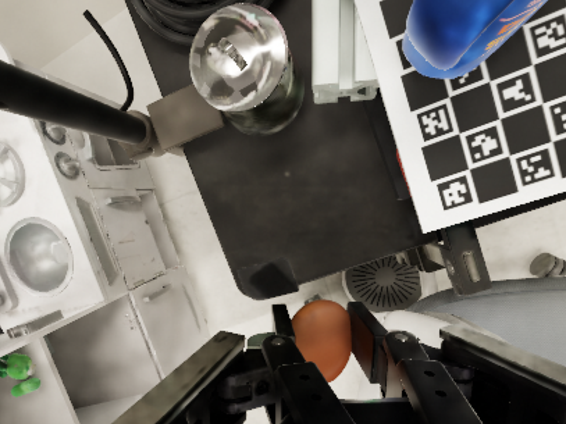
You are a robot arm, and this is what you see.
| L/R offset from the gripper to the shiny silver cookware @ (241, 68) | Left 3.8 cm |
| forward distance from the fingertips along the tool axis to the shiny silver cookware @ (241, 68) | 4.7 cm |
